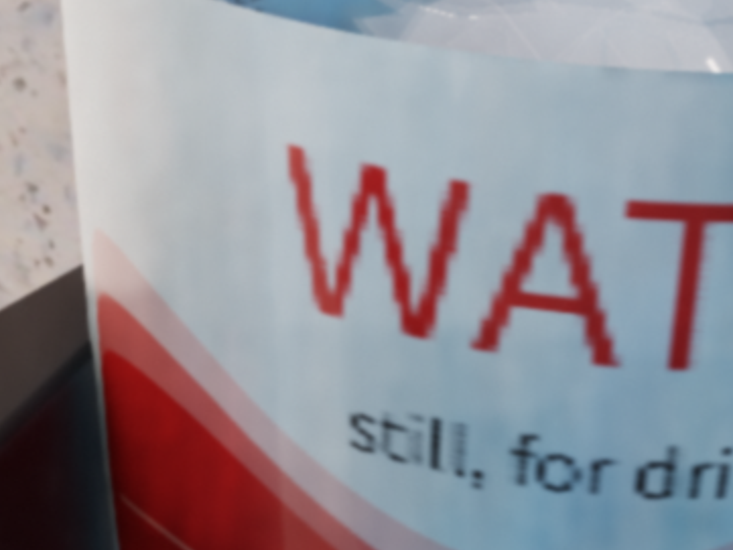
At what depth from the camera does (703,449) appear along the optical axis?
0.061 metres

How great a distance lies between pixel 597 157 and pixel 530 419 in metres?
0.013

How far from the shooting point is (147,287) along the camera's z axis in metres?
0.072

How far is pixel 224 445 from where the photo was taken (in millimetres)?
71

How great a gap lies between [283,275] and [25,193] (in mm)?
172

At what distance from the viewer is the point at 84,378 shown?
0.275 ft

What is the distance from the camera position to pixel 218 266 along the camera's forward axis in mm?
66

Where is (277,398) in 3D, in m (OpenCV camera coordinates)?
(-0.004, 0.006, 0.067)

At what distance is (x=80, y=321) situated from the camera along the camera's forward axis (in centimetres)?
8.9

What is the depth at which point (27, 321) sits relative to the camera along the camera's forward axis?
0.088m

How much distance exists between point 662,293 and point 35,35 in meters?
0.175

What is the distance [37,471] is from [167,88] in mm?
25

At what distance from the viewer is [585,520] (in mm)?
63

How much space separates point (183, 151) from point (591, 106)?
0.80 inches

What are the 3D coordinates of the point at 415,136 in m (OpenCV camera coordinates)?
(0.002, -0.006, 0.057)

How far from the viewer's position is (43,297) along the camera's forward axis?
93mm

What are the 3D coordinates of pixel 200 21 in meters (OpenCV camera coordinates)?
(-0.007, -0.011, 0.061)
